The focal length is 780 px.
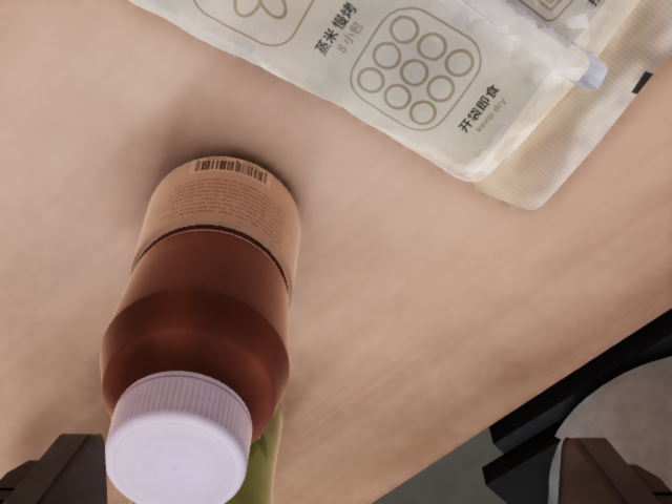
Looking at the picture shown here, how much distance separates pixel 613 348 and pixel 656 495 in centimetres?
28.8

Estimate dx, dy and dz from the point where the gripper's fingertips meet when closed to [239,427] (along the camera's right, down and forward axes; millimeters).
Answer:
(-27, 8, 70)

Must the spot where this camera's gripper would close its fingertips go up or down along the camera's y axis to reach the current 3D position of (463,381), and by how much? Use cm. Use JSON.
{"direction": "down", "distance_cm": 2.3}

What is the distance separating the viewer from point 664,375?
37.3cm

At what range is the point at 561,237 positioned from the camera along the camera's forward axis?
1.150ft

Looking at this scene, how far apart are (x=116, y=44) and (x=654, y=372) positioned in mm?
287

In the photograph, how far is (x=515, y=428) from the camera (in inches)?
16.29

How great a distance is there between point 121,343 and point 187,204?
0.07 metres

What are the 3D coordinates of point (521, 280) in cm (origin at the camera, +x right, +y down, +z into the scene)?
(8.7, 1.3, 36.2)

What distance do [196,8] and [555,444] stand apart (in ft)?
0.91

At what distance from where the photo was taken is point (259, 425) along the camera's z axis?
9.64 inches

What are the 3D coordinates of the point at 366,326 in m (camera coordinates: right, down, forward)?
(0.015, 0.036, 0.375)

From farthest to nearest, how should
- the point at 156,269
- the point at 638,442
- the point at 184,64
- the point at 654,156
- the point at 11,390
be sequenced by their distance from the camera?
the point at 11,390
the point at 638,442
the point at 654,156
the point at 184,64
the point at 156,269

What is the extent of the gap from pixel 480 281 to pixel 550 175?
0.208 ft

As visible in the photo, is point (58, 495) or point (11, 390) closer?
point (58, 495)

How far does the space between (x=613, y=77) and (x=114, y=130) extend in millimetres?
202

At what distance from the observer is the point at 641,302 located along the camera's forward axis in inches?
14.52

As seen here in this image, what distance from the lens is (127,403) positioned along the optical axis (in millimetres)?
220

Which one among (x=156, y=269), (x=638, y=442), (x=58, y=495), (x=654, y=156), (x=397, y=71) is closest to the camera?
(x=58, y=495)

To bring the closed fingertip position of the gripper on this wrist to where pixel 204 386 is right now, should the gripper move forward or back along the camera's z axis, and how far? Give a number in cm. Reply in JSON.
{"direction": "forward", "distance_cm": 6.9}

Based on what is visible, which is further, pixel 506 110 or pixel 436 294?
pixel 436 294

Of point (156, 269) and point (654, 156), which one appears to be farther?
point (654, 156)

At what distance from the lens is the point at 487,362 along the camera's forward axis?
0.39 meters

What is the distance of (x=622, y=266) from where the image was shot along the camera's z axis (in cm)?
35.8

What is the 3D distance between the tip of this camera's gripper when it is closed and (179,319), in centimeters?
9.6

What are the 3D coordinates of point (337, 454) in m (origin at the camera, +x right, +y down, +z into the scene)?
(0.001, 0.109, 0.418)

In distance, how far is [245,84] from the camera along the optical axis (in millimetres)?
314
